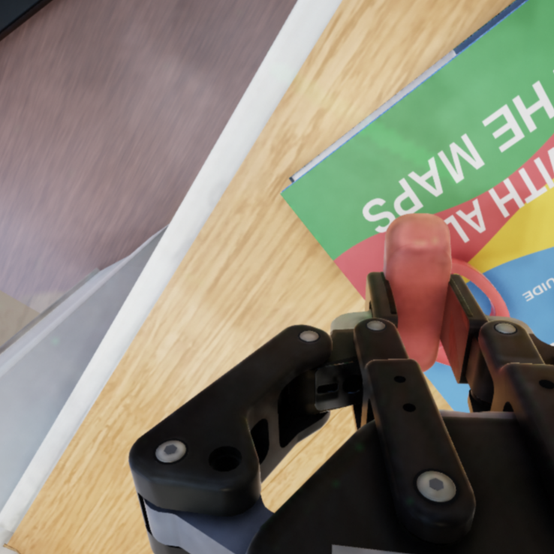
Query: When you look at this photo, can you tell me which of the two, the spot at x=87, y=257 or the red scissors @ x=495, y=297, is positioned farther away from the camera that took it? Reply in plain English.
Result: Of the two, the spot at x=87, y=257 and the red scissors @ x=495, y=297, the farther is the spot at x=87, y=257.
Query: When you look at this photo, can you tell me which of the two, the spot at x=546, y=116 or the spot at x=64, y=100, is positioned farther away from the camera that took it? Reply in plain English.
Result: Of the two, the spot at x=546, y=116 and the spot at x=64, y=100, the farther is the spot at x=64, y=100.
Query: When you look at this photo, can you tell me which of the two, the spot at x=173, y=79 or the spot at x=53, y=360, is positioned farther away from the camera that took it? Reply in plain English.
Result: Of the two, the spot at x=173, y=79 and the spot at x=53, y=360, the farther is the spot at x=173, y=79.
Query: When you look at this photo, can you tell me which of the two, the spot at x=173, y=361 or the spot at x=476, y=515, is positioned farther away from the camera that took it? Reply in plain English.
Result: Of the two, the spot at x=173, y=361 and the spot at x=476, y=515, the farther is the spot at x=173, y=361.
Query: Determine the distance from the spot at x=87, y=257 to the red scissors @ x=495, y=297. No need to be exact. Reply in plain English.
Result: The actual distance between the spot at x=87, y=257 and the red scissors @ x=495, y=297 is close to 1.06 meters.
